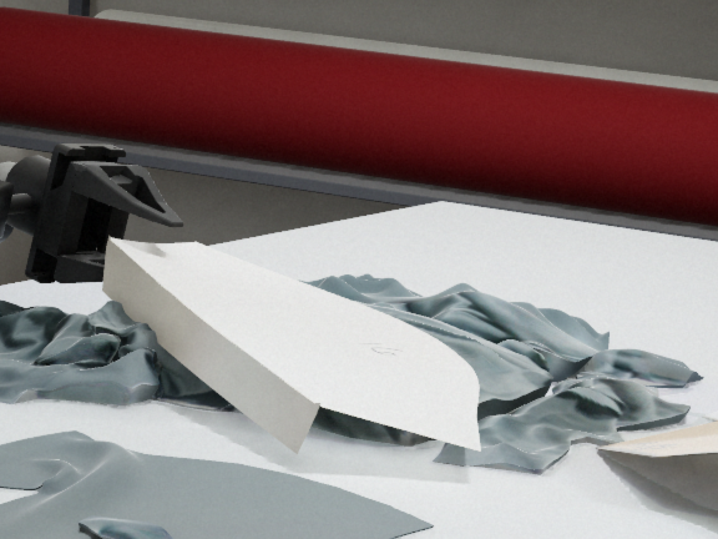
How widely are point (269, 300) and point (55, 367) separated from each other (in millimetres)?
164

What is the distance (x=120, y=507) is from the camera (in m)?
1.433

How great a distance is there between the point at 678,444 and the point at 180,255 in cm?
42.8

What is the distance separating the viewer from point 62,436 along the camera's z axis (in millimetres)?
1578

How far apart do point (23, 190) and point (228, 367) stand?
0.305 metres

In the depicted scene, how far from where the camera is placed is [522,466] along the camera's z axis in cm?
160.3

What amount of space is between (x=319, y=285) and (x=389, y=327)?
0.795 ft

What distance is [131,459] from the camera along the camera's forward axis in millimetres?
1517

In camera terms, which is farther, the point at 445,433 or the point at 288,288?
the point at 288,288

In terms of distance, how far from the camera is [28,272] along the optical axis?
187.9 centimetres

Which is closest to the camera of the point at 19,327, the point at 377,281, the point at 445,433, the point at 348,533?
the point at 348,533

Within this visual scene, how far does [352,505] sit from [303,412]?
10.4 cm

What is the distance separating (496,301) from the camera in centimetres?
193.4

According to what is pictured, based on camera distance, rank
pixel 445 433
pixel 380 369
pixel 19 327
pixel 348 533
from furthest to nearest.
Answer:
pixel 19 327 > pixel 380 369 > pixel 445 433 > pixel 348 533

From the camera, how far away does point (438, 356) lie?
5.764 feet

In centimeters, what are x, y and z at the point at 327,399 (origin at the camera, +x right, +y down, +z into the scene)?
(-1.9, 7.9, 157.6)

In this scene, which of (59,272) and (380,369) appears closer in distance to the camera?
(380,369)

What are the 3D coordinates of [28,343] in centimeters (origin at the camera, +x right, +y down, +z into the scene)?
(-23.0, 5.2, 180.4)

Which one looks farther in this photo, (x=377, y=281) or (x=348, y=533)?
(x=377, y=281)

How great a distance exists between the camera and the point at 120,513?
142.1cm

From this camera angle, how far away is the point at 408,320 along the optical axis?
1.843m

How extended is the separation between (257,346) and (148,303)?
0.434 feet

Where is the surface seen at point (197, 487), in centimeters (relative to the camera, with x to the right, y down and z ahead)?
(-9.3, 12.5, 149.3)
